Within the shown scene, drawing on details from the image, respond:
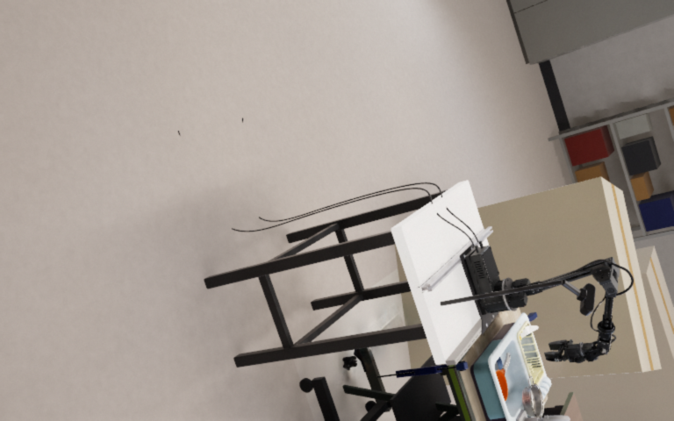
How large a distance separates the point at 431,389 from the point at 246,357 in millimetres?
735

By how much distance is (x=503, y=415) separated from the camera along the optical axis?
2024mm

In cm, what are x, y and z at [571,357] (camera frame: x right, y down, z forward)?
(71.2, 44.6, 217.2)

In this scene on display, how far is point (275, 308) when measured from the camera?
2.230 m

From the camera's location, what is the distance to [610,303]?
201.8 cm

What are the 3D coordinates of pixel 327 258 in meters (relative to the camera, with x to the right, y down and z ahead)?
(-0.027, 0.139, 2.074)

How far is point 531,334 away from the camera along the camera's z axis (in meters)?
2.299

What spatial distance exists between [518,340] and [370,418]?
2.638 feet

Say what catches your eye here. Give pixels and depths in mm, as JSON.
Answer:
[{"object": "yellow dish rack", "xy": [531, 371], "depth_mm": 2267}, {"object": "silver metal pot", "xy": [535, 407], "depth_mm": 2169}]

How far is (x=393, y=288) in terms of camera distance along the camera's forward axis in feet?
8.474

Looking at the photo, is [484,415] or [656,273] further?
[656,273]

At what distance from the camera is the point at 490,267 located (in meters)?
2.138

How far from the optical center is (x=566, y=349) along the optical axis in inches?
85.45

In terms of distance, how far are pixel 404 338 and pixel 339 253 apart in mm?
302

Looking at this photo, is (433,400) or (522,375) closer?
(522,375)

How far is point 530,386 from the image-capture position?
84.22 inches

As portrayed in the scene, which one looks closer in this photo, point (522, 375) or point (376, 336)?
point (376, 336)

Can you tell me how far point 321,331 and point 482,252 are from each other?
2.033 ft
